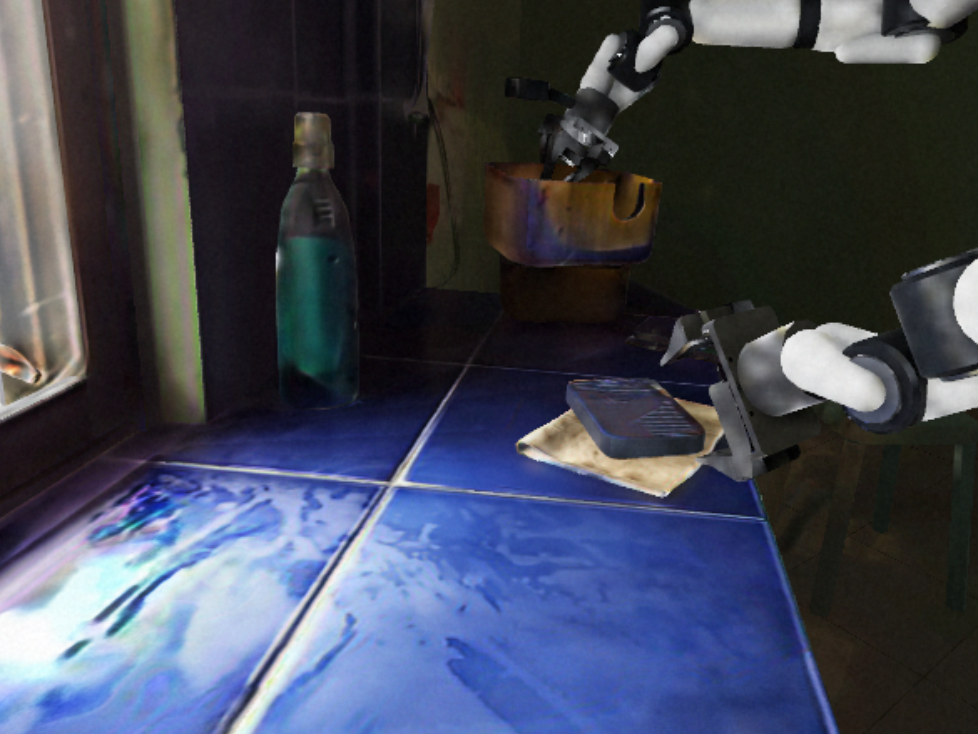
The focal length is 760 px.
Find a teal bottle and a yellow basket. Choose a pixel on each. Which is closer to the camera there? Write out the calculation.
Teal bottle: pixel (323, 330), depth ≈ 71.0 cm
Yellow basket: pixel (599, 234), depth ≈ 83.4 cm
Compare the depths: 71.0 < 83.4
Closer to the camera: teal bottle
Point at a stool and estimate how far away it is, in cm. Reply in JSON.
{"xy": [942, 430], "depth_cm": 163.1}
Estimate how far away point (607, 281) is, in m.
1.080
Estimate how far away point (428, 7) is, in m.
1.070
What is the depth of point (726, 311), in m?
0.579
